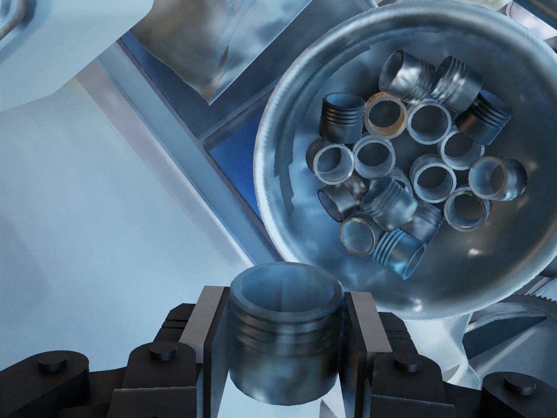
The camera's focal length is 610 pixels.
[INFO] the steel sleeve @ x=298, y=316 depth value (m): 0.139
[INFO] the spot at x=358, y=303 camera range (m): 0.144
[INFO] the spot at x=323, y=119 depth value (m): 0.402
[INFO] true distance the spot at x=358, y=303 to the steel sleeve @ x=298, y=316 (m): 0.015
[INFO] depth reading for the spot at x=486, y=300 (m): 0.393
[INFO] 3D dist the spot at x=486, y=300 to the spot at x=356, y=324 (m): 0.288
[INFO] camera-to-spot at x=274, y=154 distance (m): 0.379
